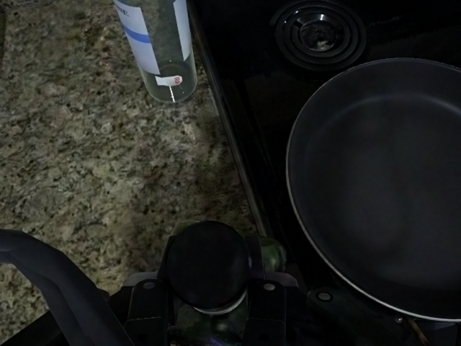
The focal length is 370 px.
Q1. to reach the clear bottle at (167, 69) the gripper should move how much each direction in its frame
A1. left: 6.8cm, up: 7.3cm, forward: 30.9cm

